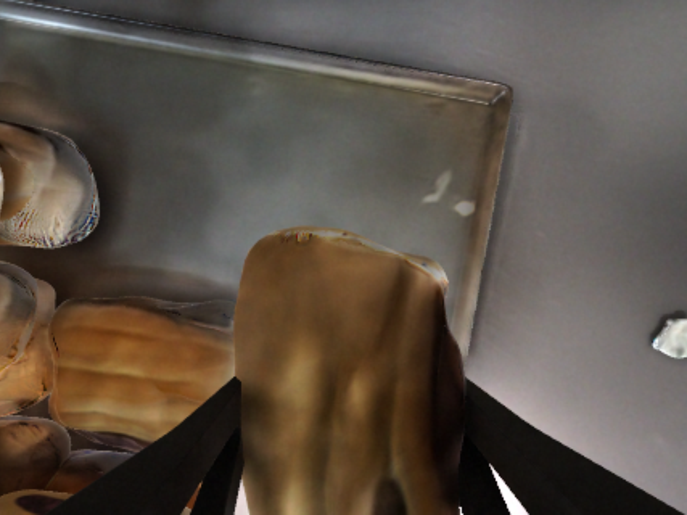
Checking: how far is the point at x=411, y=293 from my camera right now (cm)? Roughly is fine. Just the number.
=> 10
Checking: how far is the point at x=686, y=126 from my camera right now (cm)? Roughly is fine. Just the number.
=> 23
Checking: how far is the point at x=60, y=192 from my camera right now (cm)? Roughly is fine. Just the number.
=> 19
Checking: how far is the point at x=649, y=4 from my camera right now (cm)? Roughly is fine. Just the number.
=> 23
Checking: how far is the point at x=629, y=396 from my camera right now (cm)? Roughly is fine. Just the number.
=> 23
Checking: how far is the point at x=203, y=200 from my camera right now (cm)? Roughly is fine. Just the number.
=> 22
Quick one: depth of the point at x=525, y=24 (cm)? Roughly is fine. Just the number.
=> 23
